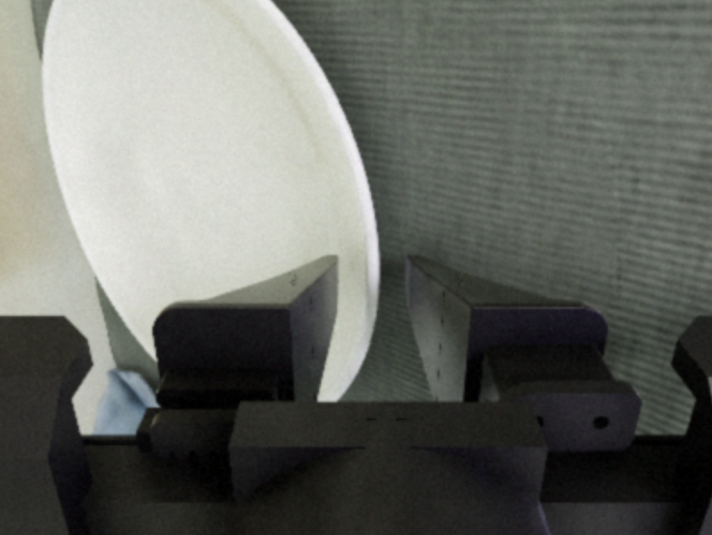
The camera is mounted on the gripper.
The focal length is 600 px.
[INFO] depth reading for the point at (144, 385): 37 centimetres
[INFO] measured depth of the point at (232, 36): 20 centimetres
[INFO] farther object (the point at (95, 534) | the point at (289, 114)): The point at (289, 114)
